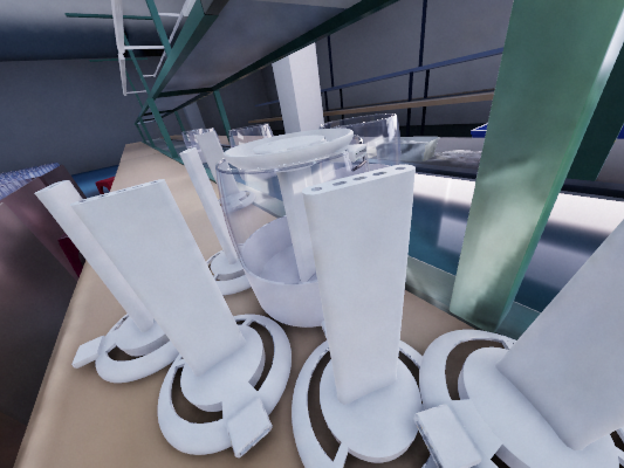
For this image, determine the depth of the standing white fitting at (x=362, y=386). [cm] A rough figure will do. Number only.

15

How far are the standing white fitting at (x=362, y=386) and the point at (x=594, y=1) from each other? [cm] A rough figure will do. Number only.

22

Which object, the point at (x=594, y=1) or the green post at (x=530, y=125), has more distance to the camera?

green post at (x=530, y=125)

Of the point at (x=492, y=130) and the point at (x=163, y=342), is the latter farther from the camera? (Y/N)

Y

What's the range from the camera to the point at (x=344, y=382)? [cm] A rough figure will do. Number only.

14

